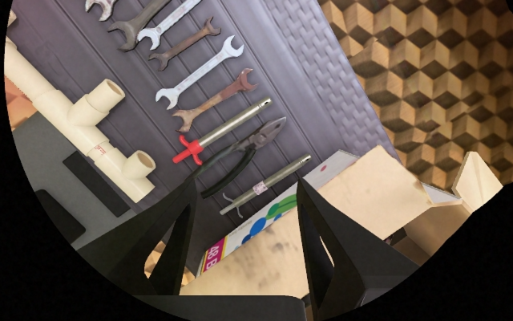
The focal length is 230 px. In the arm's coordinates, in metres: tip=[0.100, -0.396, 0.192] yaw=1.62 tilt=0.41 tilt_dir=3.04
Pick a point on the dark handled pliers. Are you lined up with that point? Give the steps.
Dark handled pliers: pixel (277, 124)
Going straight down, the gripper lands at: (243, 132)
Gap right in the image ≈ 0.054 m
Gap up in the image ≈ 0.013 m
Image right, in the arm's axes = (cos(yaw), sin(yaw)) = (cos(1.62), sin(1.62)) = (-0.049, 0.999)
Image up, in the arm's axes = (-sin(yaw), cos(yaw)) = (-0.999, -0.049)
Move = gap right · image right + gap up · image up = 0.054 · (-0.049, 0.999) + 0.013 · (-0.999, -0.049) = (-0.016, 0.053) m
Goal = tip + move = (0.100, -0.396) + (-0.016, 0.053) = (0.084, -0.343) m
Length of the move = √((-0.016)² + 0.053²) = 0.055 m
Lined up (within 0.02 m)? 0.055 ≥ 0.02, so no
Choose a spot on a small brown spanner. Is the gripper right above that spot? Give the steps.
Small brown spanner: pixel (181, 48)
Going straight down, the gripper lands at: (243, 132)
Gap right in the image ≈ -0.086 m
Gap up in the image ≈ 0.122 m
Image right, in the arm's axes = (cos(yaw), sin(yaw)) = (cos(1.62), sin(1.62)) = (-0.049, 0.999)
Image up, in the arm's axes = (-sin(yaw), cos(yaw)) = (-0.999, -0.049)
Move = gap right · image right + gap up · image up = -0.086 · (-0.049, 0.999) + 0.122 · (-0.999, -0.049) = (-0.118, -0.092) m
Goal = tip + move = (0.100, -0.396) + (-0.118, -0.092) = (-0.018, -0.488) m
Length of the move = √((-0.118)² + (-0.092)²) = 0.150 m
Lined up (within 0.02 m)? 0.150 ≥ 0.02, so no
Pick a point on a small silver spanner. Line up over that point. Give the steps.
Small silver spanner: pixel (151, 31)
Going straight down, the gripper lands at: (243, 132)
Gap right in the image ≈ -0.126 m
Gap up in the image ≈ 0.143 m
Image right, in the arm's axes = (cos(yaw), sin(yaw)) = (cos(1.62), sin(1.62)) = (-0.049, 0.999)
Image up, in the arm's axes = (-sin(yaw), cos(yaw)) = (-0.999, -0.049)
Move = gap right · image right + gap up · image up = -0.126 · (-0.049, 0.999) + 0.143 · (-0.999, -0.049) = (-0.137, -0.133) m
Goal = tip + move = (0.100, -0.396) + (-0.137, -0.133) = (-0.037, -0.529) m
Length of the move = √((-0.137)² + (-0.133)²) = 0.191 m
Lined up before the move (within 0.02 m)? 0.191 ≥ 0.02, so no
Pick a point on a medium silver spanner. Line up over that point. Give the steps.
Medium silver spanner: pixel (195, 77)
Going straight down, the gripper lands at: (243, 132)
Gap right in the image ≈ -0.069 m
Gap up in the image ≈ 0.083 m
Image right, in the arm's axes = (cos(yaw), sin(yaw)) = (cos(1.62), sin(1.62)) = (-0.049, 0.999)
Image up, in the arm's axes = (-sin(yaw), cos(yaw)) = (-0.999, -0.049)
Move = gap right · image right + gap up · image up = -0.069 · (-0.049, 0.999) + 0.083 · (-0.999, -0.049) = (-0.080, -0.073) m
Goal = tip + move = (0.100, -0.396) + (-0.080, -0.073) = (0.020, -0.469) m
Length of the move = √((-0.080)² + (-0.073)²) = 0.108 m
Lined up before the move (within 0.02 m)? 0.108 ≥ 0.02, so no
